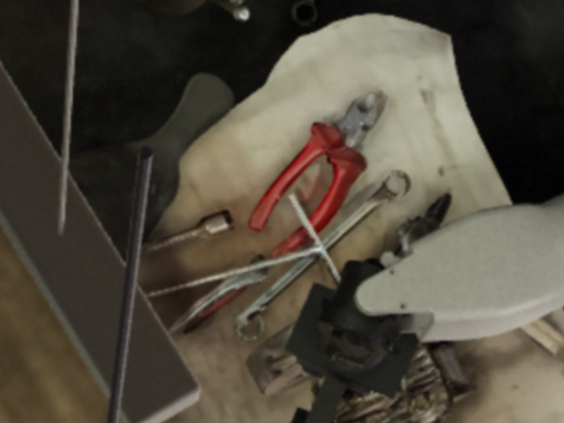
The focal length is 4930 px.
Work out how far the surface at [318, 274] is from the camera's viewpoint. Use meters.
4.53 metres
How much distance separates the camera from the surface at [58, 242] in meters?
3.06 metres
From where this photo was taken, how far away is the silver ring wrench at [259, 305] in meters?
4.50 metres
From this vantage point, how far off is the surface at [452, 238] in meters?
4.04 metres
Is distance camera to the surface at [186, 201] smaller than 1.9 metres? Return a boolean.
false
